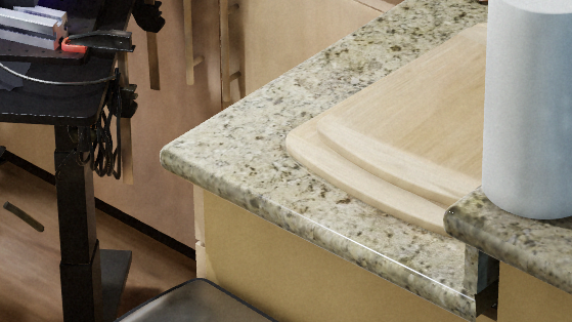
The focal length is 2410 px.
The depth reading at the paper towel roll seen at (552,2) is 2.67 m.
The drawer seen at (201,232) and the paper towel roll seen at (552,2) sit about 0.75 m from each other.
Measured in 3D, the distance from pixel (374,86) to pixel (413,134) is 0.13 m.
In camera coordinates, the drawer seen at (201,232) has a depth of 3.23 m.
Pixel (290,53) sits 3.83 m from the camera.
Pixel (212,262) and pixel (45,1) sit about 0.64 m from each other.
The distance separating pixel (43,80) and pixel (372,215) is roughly 0.66 m.
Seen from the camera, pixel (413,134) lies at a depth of 3.11 m.
